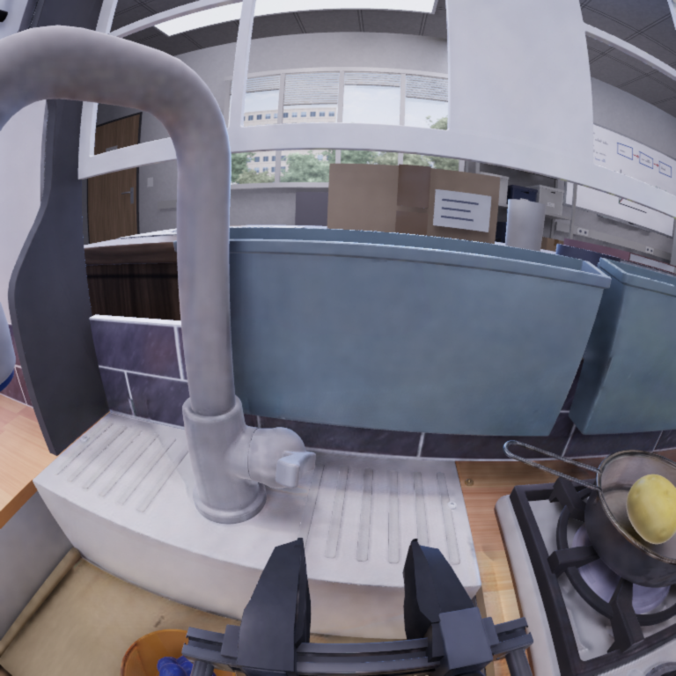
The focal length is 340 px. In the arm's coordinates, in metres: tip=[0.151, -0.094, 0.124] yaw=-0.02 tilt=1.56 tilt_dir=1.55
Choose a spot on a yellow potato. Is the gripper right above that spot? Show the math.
Yellow potato: pixel (643, 498)
Where the gripper would land: (338, 664)
Error right in the image: about 0.160 m
Error up in the image: about 0.008 m
Image right, in the arm's axes = (cos(yaw), sin(yaw)) = (cos(-0.02), sin(-0.02)) = (1.000, -0.020)
Image up, in the arm's axes = (-sin(yaw), cos(yaw)) = (0.020, 1.000)
Move = error right * image right + error up * image up = 0.160 * (1.000, -0.020) + 0.008 * (0.020, 1.000) = (0.160, 0.005) m
Target = tip + move = (0.151, -0.094) + (0.160, 0.005) = (0.311, -0.089) m
Length of the move = sqrt(0.160^2 + 0.005^2) = 0.160 m
Lined up (within 0.02 m)? 0.160 >= 0.02, so no
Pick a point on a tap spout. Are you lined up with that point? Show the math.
Tap spout: pixel (84, 68)
Where the gripper would land: (338, 664)
Error right in the image: about -0.090 m
Error up in the image: about 0.014 m
Image right, in the arm's axes = (cos(yaw), sin(yaw)) = (cos(-0.02), sin(-0.02)) = (1.000, -0.020)
Image up, in the arm's axes = (-sin(yaw), cos(yaw)) = (0.020, 1.000)
Move = error right * image right + error up * image up = -0.090 * (1.000, -0.020) + 0.014 * (0.020, 1.000) = (-0.090, 0.016) m
Target = tip + move = (0.151, -0.094) + (-0.090, 0.016) = (0.061, -0.078) m
Length of the move = sqrt((-0.090)^2 + 0.016^2) = 0.091 m
Lined up (within 0.02 m)? 0.091 >= 0.02, so no
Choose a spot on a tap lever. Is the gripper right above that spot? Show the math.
Tap lever: pixel (269, 466)
Where the gripper would land: (338, 664)
Error right in the image: about -0.041 m
Error up in the image: about 0.065 m
Image right, in the arm's axes = (cos(yaw), sin(yaw)) = (cos(-0.02), sin(-0.02)) = (1.000, -0.020)
Image up, in the arm's axes = (-sin(yaw), cos(yaw)) = (0.020, 1.000)
Move = error right * image right + error up * image up = -0.041 * (1.000, -0.020) + 0.065 * (0.020, 1.000) = (-0.040, 0.066) m
Target = tip + move = (0.151, -0.094) + (-0.040, 0.066) = (0.111, -0.028) m
Length of the move = sqrt((-0.040)^2 + 0.066^2) = 0.077 m
Lined up (within 0.02 m)? 0.077 >= 0.02, so no
